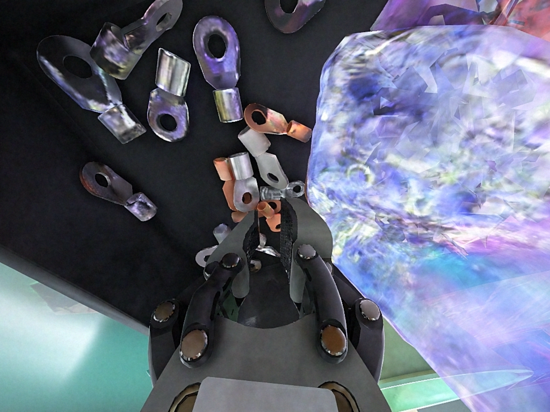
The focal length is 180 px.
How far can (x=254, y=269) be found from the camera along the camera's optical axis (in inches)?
7.39

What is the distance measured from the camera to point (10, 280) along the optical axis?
107.6cm

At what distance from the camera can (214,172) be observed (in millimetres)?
128

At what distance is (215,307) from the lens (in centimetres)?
6.6

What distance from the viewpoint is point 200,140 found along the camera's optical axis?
4.51 inches

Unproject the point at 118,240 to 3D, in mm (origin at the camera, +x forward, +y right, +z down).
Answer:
(114, -97, 21)

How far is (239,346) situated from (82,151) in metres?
0.133

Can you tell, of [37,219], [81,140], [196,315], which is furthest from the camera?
[81,140]

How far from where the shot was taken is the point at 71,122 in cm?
10.1

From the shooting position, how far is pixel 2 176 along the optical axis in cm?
7.5

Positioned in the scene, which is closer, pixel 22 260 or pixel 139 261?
pixel 22 260

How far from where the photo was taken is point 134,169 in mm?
120

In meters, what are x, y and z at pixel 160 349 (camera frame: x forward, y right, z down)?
(0.065, -0.040, 0.051)

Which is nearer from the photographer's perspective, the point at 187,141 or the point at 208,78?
the point at 208,78

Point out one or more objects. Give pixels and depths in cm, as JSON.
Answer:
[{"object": "copper terminal", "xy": [269, 214], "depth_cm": 13.8}, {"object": "silver terminal", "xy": [165, 102], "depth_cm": 9.8}]

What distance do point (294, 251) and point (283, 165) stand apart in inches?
2.60

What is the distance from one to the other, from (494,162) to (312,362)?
3.73 inches

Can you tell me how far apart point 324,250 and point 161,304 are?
7.6 centimetres
